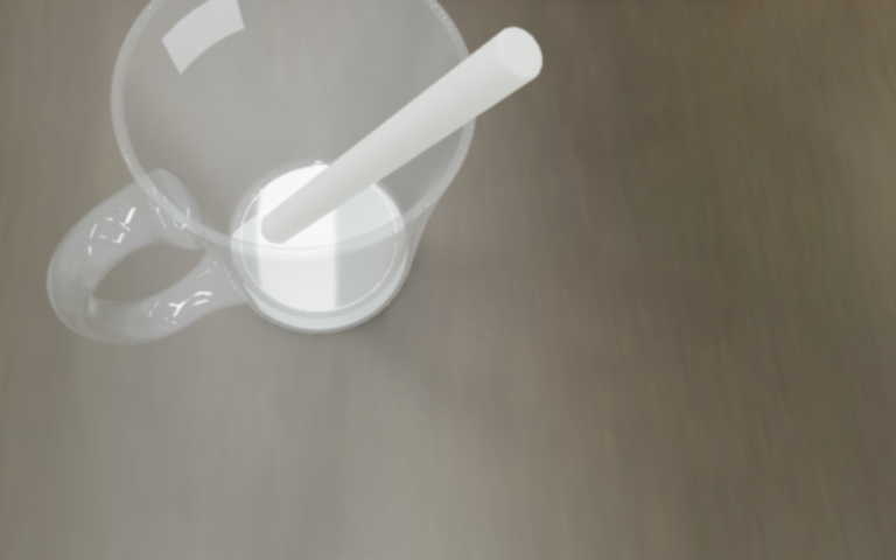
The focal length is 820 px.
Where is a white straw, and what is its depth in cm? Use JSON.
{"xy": [461, 84], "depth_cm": 17.3}
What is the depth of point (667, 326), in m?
0.289
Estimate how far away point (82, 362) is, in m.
0.266
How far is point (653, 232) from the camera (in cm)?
30.1
